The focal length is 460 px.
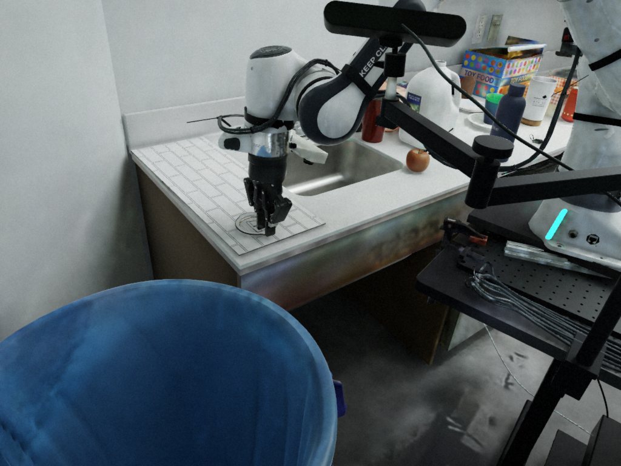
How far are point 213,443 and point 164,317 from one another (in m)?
0.366

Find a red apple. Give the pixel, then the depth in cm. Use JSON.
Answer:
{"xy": [416, 158], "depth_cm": 123.2}

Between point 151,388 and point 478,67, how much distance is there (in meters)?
1.736

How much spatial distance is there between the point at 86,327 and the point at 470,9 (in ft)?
6.023

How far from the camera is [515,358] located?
188.3cm

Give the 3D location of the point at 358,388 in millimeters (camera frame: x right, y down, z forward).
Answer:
(181, 582, 1713)

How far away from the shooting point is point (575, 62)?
795 mm

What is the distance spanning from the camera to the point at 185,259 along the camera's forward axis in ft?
3.876

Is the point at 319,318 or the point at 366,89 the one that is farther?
the point at 319,318

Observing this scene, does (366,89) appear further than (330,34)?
No

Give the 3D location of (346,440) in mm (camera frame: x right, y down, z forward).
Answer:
(121, 696, 1532)

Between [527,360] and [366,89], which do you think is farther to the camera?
[527,360]

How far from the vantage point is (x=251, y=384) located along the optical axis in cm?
93.2

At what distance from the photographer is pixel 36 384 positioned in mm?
771

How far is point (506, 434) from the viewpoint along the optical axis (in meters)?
1.586

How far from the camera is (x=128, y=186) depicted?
1315 mm

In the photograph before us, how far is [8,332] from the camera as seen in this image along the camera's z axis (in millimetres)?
940

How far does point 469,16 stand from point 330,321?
4.605 ft
